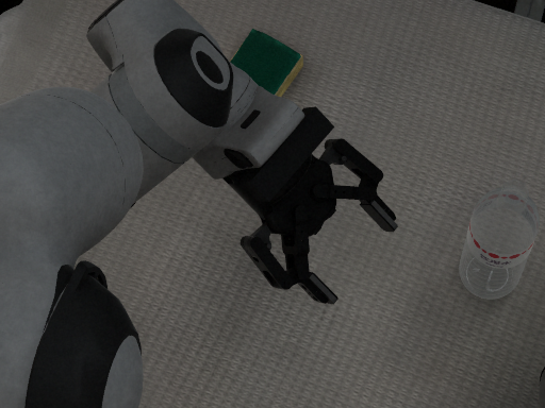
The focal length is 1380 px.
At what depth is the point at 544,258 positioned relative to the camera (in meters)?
1.464

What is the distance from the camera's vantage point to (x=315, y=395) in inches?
55.78

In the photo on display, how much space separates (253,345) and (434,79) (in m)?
0.370

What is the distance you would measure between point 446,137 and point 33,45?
48.5 centimetres

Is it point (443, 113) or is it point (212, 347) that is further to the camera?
point (443, 113)

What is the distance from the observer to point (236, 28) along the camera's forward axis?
5.197 feet

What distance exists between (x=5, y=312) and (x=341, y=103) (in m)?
0.834

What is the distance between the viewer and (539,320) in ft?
4.716

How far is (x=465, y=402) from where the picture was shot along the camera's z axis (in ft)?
4.619

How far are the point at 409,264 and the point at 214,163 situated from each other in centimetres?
33.4

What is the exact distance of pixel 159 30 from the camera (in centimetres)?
114.6

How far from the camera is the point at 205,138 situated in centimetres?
112.1

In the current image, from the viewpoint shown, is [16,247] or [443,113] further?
[443,113]

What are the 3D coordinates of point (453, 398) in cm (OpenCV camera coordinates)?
(18.6, 20.0, 141.0)

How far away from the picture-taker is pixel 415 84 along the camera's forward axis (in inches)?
60.94

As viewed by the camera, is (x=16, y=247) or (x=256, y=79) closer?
(x=16, y=247)

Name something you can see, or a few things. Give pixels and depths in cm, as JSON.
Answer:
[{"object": "clear plastic bottle", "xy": [494, 239], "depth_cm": 129.4}]

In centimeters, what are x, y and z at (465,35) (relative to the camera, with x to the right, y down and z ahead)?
(22.0, -19.2, 156.9)
